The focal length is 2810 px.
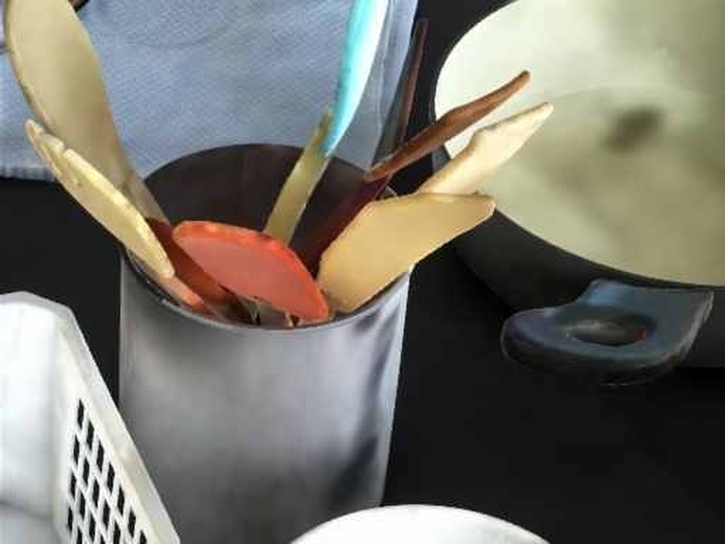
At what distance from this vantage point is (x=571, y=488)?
136.2 centimetres

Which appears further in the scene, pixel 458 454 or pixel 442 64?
pixel 442 64

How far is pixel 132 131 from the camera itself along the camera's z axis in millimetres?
1542

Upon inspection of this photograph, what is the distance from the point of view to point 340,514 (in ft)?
4.257

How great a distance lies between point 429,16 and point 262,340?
1.616ft

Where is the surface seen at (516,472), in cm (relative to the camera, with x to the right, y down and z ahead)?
(7.5, 9.8, 136.7)

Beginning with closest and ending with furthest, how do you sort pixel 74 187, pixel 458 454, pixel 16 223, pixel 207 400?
pixel 74 187 < pixel 207 400 < pixel 458 454 < pixel 16 223

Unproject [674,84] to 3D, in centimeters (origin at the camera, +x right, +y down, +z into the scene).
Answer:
(17.9, -10.7, 160.4)

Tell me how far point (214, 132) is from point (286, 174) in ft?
0.804

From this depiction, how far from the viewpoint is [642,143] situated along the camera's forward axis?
1571 mm

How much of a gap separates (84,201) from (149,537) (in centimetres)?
14.4

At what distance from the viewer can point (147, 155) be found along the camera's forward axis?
1521mm

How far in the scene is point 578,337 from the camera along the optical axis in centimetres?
134.6

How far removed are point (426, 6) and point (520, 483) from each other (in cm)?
40.3

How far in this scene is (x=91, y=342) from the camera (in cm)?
141.6

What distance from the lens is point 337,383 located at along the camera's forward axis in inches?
48.72
